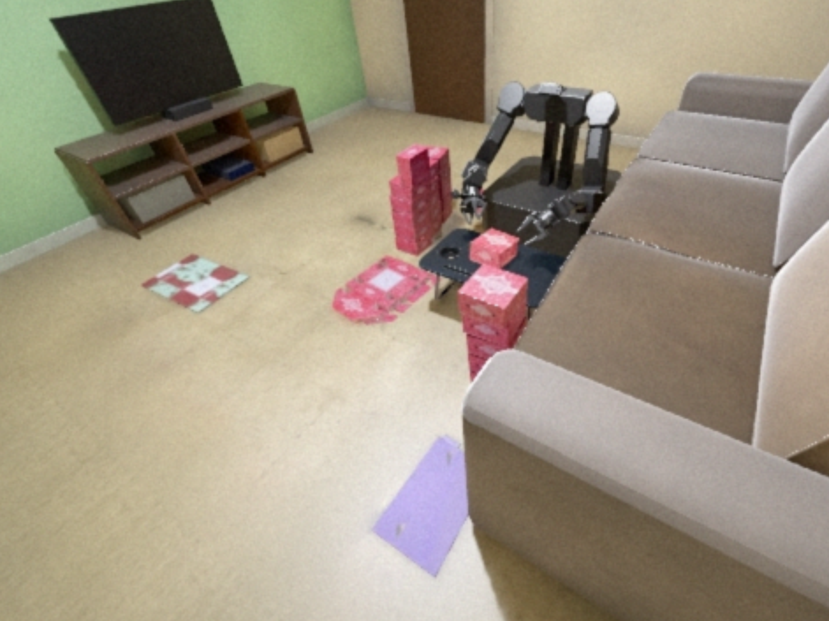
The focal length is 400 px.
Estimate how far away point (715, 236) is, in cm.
130.2
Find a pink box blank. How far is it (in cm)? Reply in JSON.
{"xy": [386, 280], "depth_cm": 197.2}
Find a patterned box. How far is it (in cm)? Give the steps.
Location: (477, 301)
Opposite edges: (464, 283), (520, 306)
Size in pixels = √((520 − 464)² + (306 − 283)²) = 61 px
Real size ≈ 16.4 cm
Depth = focal length × real size / size in pixels = 400 × 16.4 / 61 = 107.5 cm
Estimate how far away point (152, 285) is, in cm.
206.7
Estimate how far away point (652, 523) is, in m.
0.62
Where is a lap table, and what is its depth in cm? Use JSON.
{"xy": [440, 252], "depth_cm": 174.4}
